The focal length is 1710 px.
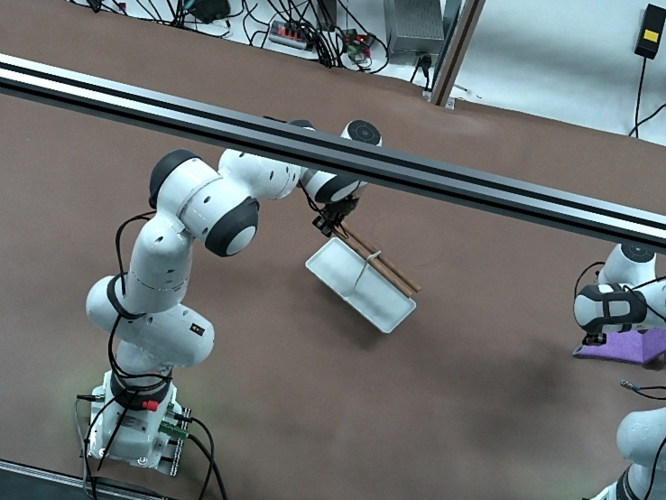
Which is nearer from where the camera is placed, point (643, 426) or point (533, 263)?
point (643, 426)

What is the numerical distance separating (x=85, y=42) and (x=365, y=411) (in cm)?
112.6

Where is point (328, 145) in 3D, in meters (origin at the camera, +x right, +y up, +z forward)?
(-0.006, 0.148, 2.429)

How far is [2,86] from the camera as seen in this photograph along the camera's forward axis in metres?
2.413

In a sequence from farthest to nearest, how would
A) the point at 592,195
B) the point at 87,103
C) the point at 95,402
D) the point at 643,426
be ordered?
1. the point at 592,195
2. the point at 95,402
3. the point at 643,426
4. the point at 87,103

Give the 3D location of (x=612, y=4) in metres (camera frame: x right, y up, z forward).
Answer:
(0.718, 0.630, 4.394)

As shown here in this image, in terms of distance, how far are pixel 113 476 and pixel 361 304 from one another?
2.175 feet

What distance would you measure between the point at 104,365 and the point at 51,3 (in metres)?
0.979

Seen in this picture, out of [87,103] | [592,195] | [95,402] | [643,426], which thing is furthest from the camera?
[592,195]

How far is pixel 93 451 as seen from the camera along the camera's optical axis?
11.284 ft

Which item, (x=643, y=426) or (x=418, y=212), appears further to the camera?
(x=418, y=212)

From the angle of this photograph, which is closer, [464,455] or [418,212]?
[464,455]

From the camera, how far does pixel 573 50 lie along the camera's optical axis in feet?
14.064

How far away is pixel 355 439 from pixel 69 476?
23.55 inches

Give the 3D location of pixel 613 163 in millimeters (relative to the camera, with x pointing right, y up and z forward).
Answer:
(673, 207, 4104)

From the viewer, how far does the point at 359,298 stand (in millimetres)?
3703

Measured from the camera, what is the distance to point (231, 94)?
4.016 meters

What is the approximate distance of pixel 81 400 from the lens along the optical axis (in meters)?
3.523

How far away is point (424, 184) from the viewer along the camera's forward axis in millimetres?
2435

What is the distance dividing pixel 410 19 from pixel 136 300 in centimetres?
129.5

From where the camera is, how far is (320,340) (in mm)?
3699

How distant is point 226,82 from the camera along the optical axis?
4031 mm

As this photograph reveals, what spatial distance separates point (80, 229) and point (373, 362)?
702mm
